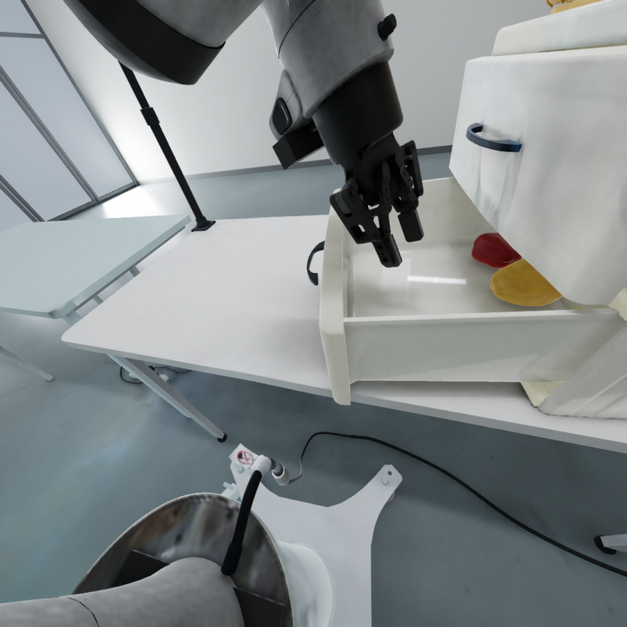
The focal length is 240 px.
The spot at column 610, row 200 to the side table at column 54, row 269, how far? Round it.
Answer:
Just about 127 cm.
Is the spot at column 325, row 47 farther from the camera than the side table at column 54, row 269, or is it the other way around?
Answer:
Probably the side table at column 54, row 269.
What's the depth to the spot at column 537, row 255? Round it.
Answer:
22 cm from the camera.
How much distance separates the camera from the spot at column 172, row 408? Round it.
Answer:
Roughly 123 cm.
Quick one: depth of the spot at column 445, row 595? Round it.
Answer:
Its depth is about 67 cm.
